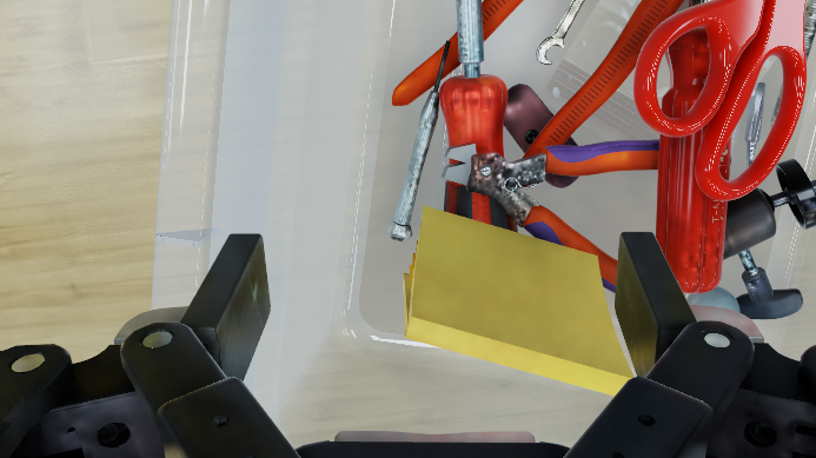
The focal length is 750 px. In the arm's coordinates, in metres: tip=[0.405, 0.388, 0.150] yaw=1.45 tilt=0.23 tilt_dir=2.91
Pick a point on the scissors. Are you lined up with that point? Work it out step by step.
Scissors: pixel (774, 13)
Going straight down, the gripper lands at: (437, 154)
Error right in the picture ~ 0.126 m
Error up in the picture ~ 0.061 m
Picture right, in the arm's axes = (cos(yaw), sin(yaw)) = (cos(1.45), sin(1.45)) = (0.121, 0.993)
Picture up, in the arm's axes = (-sin(yaw), cos(yaw)) = (-0.993, 0.121)
Move = error right * picture right + error up * picture up = 0.126 * (0.121, 0.993) + 0.061 * (-0.993, 0.121) = (-0.045, 0.132) m
Goal = tip + move = (0.405, 0.388) + (-0.045, 0.132) = (0.360, 0.520) m
Distance to move = sqrt((-0.045)**2 + 0.132**2) = 0.139 m
Lined up (within 0.02 m)? 0.139 >= 0.02, so no
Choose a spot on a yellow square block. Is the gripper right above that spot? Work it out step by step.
Yellow square block: pixel (519, 311)
Going straight down, the gripper lands at: (437, 154)
Error right in the picture ~ 0.028 m
Error up in the picture ~ -0.043 m
Picture right, in the arm's axes = (cos(yaw), sin(yaw)) = (cos(1.45), sin(1.45)) = (0.121, 0.993)
Picture up, in the arm's axes = (-sin(yaw), cos(yaw)) = (-0.993, 0.121)
Move = error right * picture right + error up * picture up = 0.028 * (0.121, 0.993) + (-0.043) * (-0.993, 0.121) = (0.046, 0.023) m
Goal = tip + move = (0.405, 0.388) + (0.046, 0.023) = (0.451, 0.411) m
Distance to move = sqrt(0.046**2 + 0.023**2) = 0.051 m
Lined up (within 0.02 m)? 0.051 >= 0.02, so no
